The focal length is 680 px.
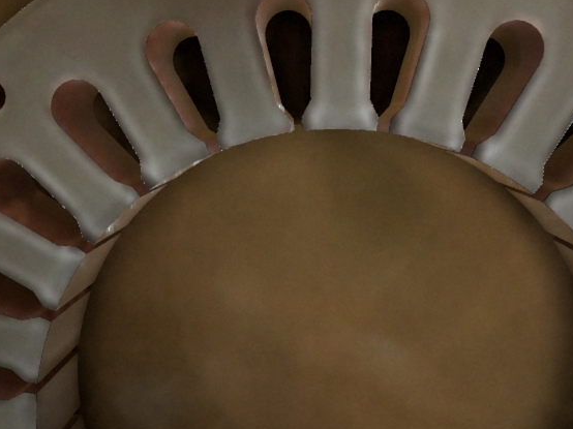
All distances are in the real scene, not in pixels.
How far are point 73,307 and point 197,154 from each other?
31 millimetres

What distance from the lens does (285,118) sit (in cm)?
8.1

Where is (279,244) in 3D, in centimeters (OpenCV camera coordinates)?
(-0.1, 0.4, 10.1)

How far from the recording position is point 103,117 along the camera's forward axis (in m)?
0.099

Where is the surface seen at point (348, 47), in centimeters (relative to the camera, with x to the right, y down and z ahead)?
(0.7, -1.9, 8.0)

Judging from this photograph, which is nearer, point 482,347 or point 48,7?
point 48,7

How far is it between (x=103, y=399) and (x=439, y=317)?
5.3 cm

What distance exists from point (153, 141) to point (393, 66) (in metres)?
0.036

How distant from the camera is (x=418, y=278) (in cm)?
10.1

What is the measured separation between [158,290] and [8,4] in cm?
4.6

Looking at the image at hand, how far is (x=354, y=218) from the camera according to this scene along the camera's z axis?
0.100m

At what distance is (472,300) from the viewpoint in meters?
0.101

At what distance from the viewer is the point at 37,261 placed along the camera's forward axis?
85 millimetres

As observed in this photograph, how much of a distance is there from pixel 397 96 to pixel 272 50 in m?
0.019

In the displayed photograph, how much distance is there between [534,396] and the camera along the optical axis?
4.03 inches

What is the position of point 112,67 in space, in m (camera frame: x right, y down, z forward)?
(-0.021, -0.017, 0.081)

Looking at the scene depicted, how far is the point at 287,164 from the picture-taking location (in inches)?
3.89

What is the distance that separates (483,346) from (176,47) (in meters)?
0.063

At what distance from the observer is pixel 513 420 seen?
103mm

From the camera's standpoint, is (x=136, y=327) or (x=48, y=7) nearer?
(x=48, y=7)
